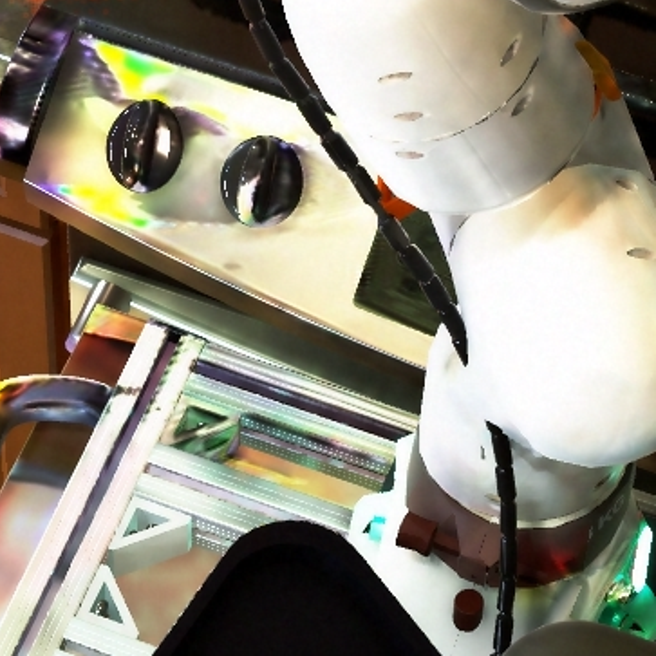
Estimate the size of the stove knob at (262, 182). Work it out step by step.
Physical span ≈ 5.6 cm
Edge pixels: (262, 135), (262, 227)
Span in pixels = 227 - 135 = 92 px
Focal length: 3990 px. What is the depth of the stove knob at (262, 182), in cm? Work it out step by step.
Depth = focal length · physical span / span in pixels = 3990 · 5.6 / 92 = 242.9 cm
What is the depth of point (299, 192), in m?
2.366
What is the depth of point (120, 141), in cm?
238.5
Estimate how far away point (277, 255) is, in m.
2.368
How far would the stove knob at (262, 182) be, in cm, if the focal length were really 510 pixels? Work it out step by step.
Depth = focal length · physical span / span in pixels = 510 · 5.6 / 92 = 31.0 cm
